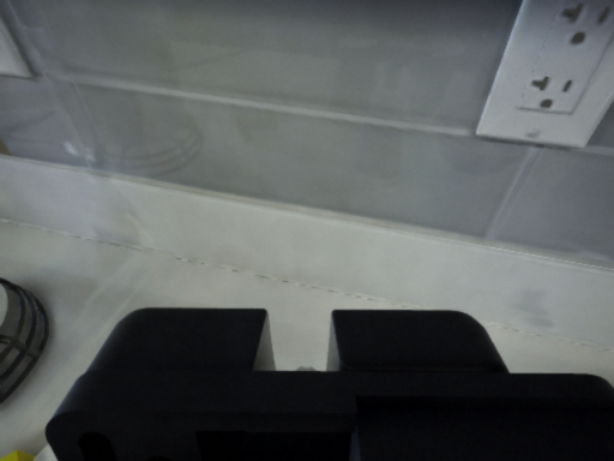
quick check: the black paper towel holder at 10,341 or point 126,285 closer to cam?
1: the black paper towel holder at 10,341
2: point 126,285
1
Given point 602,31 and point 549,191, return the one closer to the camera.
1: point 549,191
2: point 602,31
2
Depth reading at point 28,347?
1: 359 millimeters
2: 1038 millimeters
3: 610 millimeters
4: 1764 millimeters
1
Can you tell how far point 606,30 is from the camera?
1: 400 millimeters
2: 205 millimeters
2
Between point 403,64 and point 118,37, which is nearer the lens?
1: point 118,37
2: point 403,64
2
